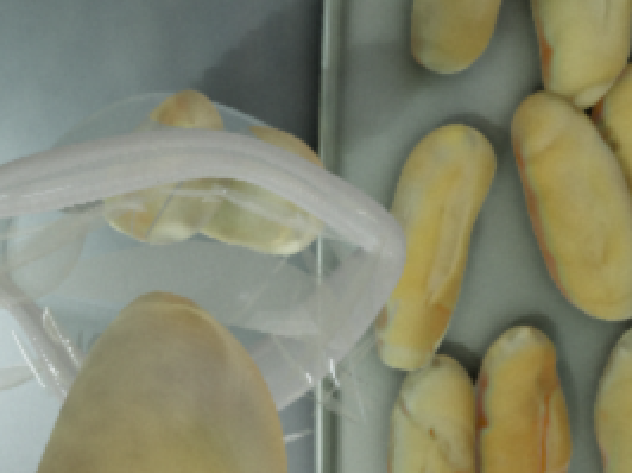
Distance of the spot at pixel column 329, row 127 from camera < 60 centimeters? Reply YES or NO. -> YES
Depth to the clear plastic bag at column 348, row 274, please. Use cm. Reply in plain English. -> 25.6 centimeters.
The clear plastic bag at column 348, row 274 is how far from the spot at pixel column 329, row 127 (cm)? Reply in plain English. -> My estimate is 18.1 centimeters.
In this picture, how far from the camera is the spot at pixel column 24, row 407 (cm)? Reply in plain English. -> Somewhere near 44.5 centimeters.
Give the depth of the spot at pixel column 331, row 162 relative to the camera. Use cm. Reply in plain English. -> 43.5 centimeters or so.
